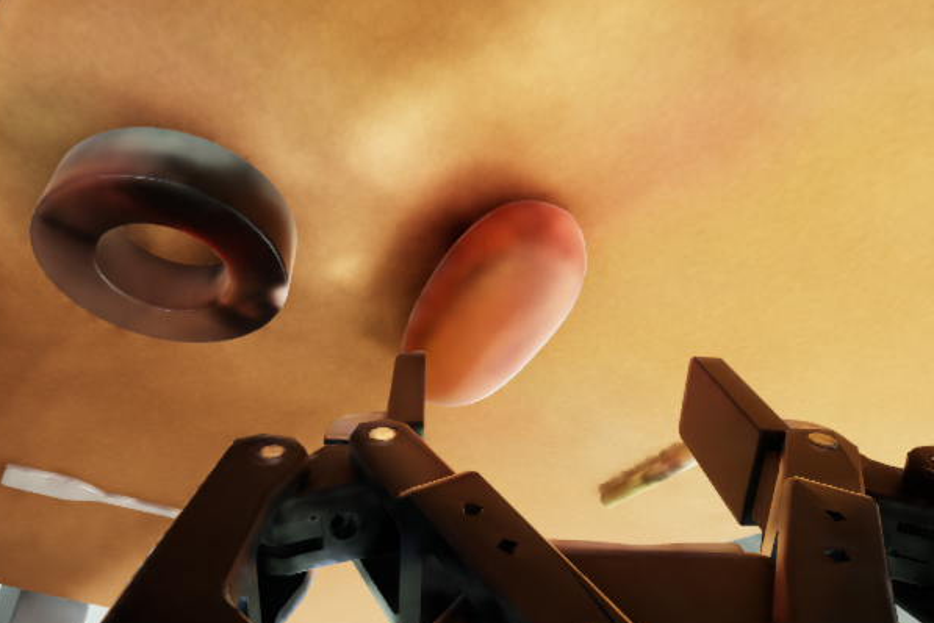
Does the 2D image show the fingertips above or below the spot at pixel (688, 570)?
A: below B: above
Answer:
B
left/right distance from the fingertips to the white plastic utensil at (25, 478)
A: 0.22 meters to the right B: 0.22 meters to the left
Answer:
B
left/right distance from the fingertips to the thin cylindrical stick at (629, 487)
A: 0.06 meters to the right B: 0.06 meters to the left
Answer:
A
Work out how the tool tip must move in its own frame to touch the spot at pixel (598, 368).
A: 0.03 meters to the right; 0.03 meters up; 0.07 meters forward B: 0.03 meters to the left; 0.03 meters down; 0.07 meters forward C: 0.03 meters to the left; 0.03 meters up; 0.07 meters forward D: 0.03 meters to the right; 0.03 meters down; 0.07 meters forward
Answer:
D
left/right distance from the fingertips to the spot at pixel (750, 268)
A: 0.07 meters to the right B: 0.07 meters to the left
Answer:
A
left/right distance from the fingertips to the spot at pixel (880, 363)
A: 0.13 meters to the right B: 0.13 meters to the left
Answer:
A
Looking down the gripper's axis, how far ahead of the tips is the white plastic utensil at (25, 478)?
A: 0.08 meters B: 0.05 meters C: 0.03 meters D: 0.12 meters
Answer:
D
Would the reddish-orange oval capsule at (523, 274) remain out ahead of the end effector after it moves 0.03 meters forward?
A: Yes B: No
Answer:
B
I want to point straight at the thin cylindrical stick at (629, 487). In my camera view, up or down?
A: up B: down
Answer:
B
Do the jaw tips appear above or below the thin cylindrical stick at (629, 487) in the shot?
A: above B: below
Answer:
A
